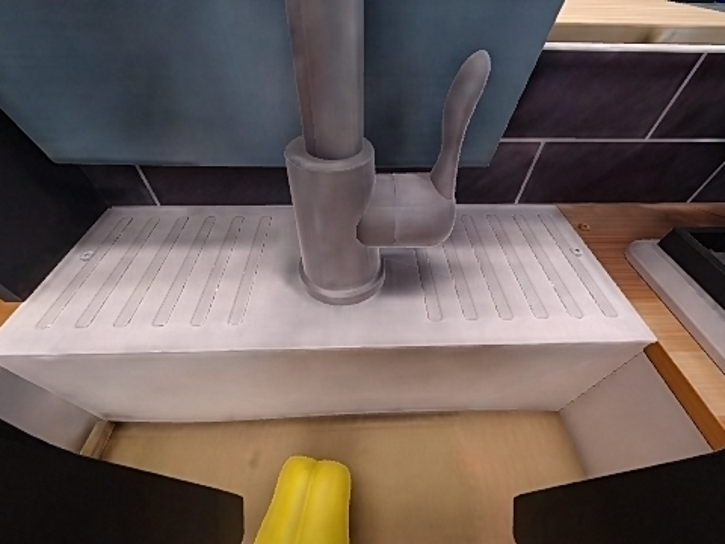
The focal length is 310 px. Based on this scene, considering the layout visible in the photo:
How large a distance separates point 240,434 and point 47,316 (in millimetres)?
131

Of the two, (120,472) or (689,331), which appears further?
(689,331)

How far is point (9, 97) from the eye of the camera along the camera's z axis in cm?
13.5

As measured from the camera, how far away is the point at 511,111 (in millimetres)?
144

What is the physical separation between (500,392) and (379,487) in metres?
0.10

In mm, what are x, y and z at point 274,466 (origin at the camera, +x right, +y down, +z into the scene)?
(-57, 126, 200)

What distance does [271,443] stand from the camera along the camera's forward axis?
0.21 meters

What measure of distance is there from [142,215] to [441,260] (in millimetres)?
204

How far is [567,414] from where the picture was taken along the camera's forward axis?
218 mm

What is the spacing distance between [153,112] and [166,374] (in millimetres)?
129

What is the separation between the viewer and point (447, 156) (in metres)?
0.12

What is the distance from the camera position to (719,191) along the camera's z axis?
220 millimetres

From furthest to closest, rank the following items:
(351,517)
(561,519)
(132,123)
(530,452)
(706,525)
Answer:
(530,452)
(351,517)
(132,123)
(561,519)
(706,525)

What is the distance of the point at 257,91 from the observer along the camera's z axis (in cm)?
13.4

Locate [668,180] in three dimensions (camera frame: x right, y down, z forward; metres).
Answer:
(0.215, -0.064, 0.213)

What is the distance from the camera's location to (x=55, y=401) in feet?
0.59

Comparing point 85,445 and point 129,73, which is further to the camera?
point 85,445

